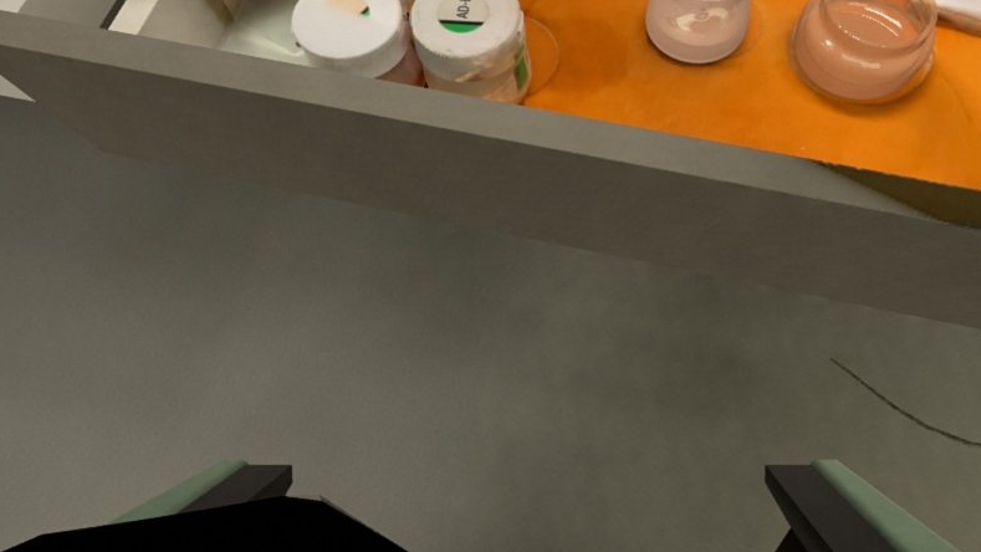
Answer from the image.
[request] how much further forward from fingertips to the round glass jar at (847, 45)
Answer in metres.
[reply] 0.233 m
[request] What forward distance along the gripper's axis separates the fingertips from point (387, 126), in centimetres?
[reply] 16.9 cm
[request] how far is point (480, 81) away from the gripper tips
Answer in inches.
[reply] 10.3 in
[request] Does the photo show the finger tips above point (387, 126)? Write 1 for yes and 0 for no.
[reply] 0
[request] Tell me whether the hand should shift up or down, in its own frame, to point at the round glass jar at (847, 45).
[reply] up
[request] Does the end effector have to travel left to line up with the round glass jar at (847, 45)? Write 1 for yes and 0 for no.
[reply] 0
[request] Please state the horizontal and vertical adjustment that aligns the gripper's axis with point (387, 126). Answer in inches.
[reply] left 3.1 in; up 3.7 in
